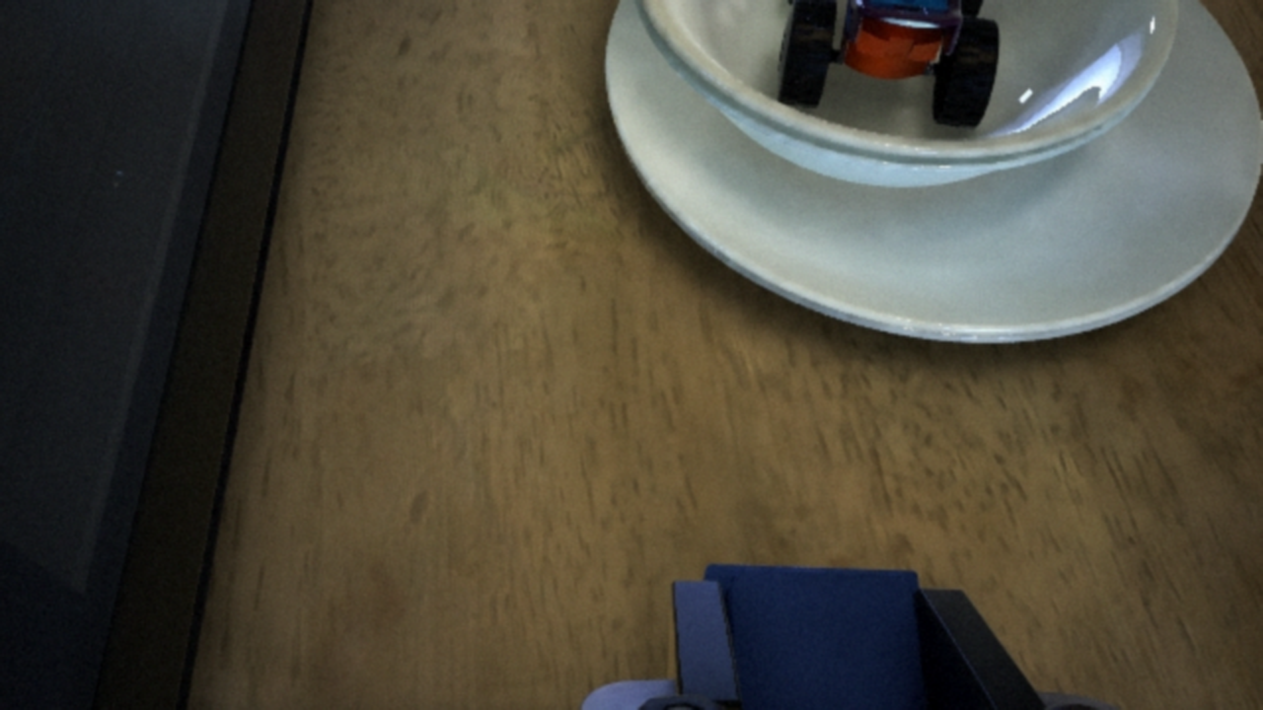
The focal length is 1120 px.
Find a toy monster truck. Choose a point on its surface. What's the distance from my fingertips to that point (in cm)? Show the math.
Where the fingertips would meet: at (811, 645), depth ≈ 16.5 cm
Toy monster truck: at (810, 34), depth ≈ 27.5 cm
Ahead = object depth - fingertip depth = 27.5 - 16.5 = 11.0 cm
Right of the fingertips ≈ 1.7 cm
Down from the fingertips ≈ -12.2 cm
Distance = √(ahead² + right² + down²) = √(11.0² + 1.7² + (-12.2)²) = 16.5 cm
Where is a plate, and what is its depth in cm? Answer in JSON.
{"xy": [833, 314], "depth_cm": 25.6}
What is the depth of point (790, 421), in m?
0.260
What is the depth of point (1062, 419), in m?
0.261
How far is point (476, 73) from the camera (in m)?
0.323
